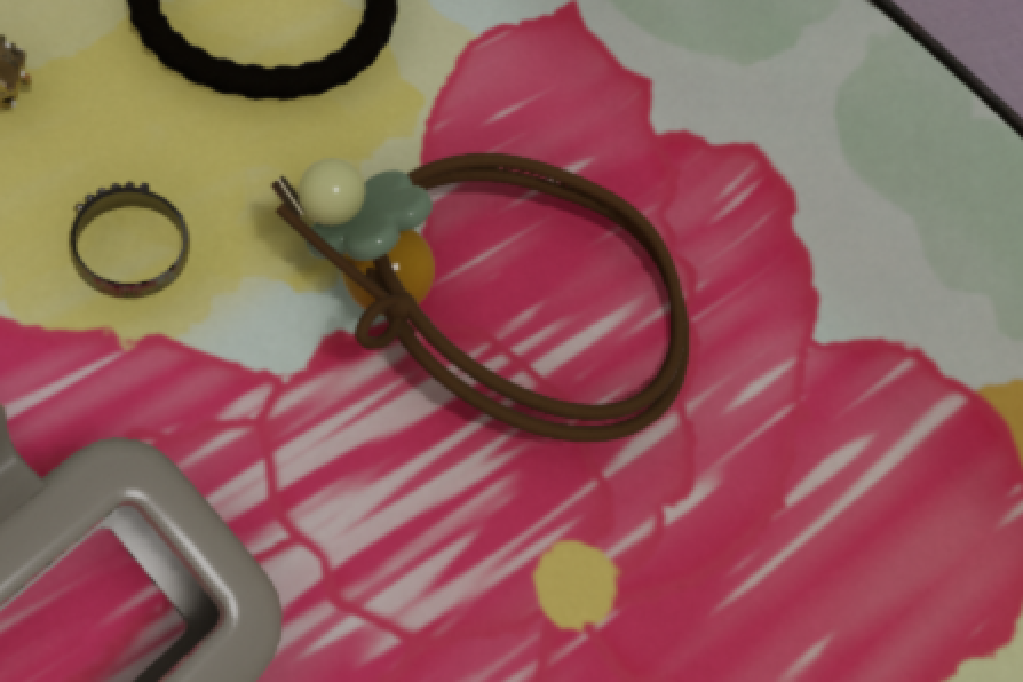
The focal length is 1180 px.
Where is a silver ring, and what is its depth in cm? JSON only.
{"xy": [140, 193], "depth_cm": 21.3}
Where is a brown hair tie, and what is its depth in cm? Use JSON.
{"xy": [385, 234], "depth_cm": 19.3}
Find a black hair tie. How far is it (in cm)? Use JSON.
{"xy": [191, 62], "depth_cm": 22.9}
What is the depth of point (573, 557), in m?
0.19
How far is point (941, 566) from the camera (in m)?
0.20
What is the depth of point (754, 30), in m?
0.23
